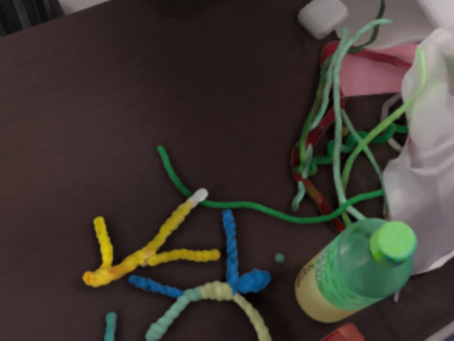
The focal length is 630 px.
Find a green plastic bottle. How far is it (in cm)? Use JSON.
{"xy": [317, 288], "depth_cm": 54.3}
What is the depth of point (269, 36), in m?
0.73
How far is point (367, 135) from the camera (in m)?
0.67
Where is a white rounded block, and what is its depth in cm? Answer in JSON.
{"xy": [336, 13], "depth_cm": 73.8}
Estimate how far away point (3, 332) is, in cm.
56.8
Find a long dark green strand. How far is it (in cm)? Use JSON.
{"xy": [302, 139], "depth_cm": 66.3}
